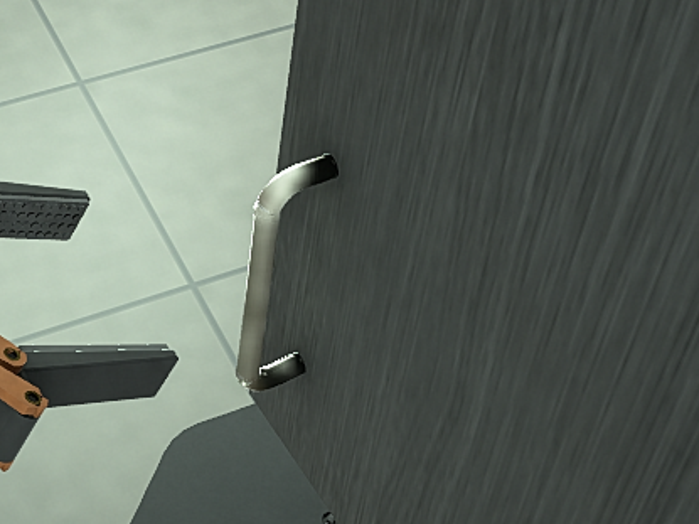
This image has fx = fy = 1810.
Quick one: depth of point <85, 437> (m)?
2.20 meters
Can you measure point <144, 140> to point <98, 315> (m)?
0.32 meters
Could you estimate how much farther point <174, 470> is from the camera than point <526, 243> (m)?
1.14 meters
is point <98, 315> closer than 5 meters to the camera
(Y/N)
Y
